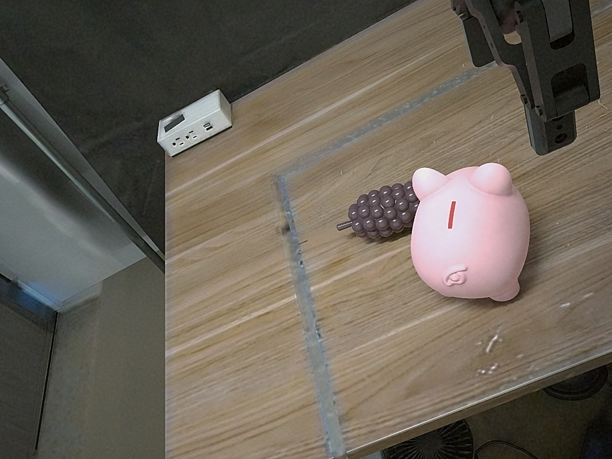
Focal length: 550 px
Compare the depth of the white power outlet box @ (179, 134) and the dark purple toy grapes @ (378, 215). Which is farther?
Between the white power outlet box @ (179, 134) and the dark purple toy grapes @ (378, 215), the more distant from the lens is the white power outlet box.
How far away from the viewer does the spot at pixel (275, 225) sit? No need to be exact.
In camera coordinates, the spot at pixel (275, 225) has a depth of 83 cm.
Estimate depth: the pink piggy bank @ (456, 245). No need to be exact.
Relative to the camera, the pink piggy bank @ (456, 245) sits at a depth of 54 cm.
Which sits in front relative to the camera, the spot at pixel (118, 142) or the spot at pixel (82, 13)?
Looking at the spot at pixel (118, 142) and the spot at pixel (82, 13), what sits nearer the lens is the spot at pixel (82, 13).
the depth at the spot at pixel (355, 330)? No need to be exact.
The picture puts the spot at pixel (355, 330) at a depth of 66 cm.
